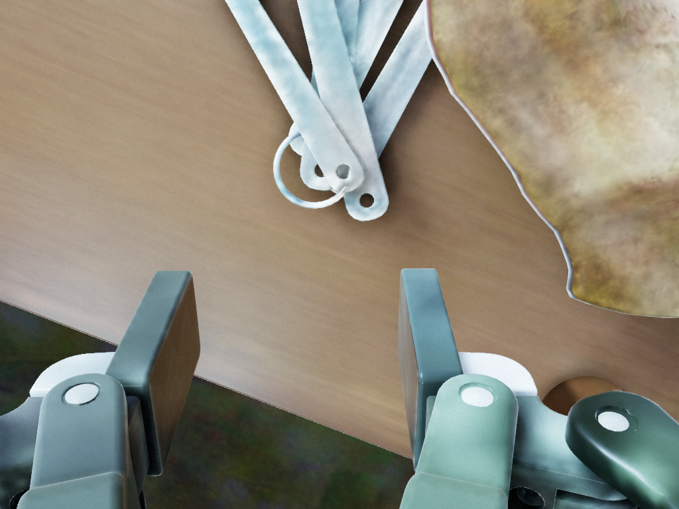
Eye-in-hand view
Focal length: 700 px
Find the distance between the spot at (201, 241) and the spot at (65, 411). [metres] Best guess: 0.123 m.
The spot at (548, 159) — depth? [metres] Around 0.159 m.
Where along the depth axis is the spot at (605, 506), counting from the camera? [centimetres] About 9.8 cm from the camera.
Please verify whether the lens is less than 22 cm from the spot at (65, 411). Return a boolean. true
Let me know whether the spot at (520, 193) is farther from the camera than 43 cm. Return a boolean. false
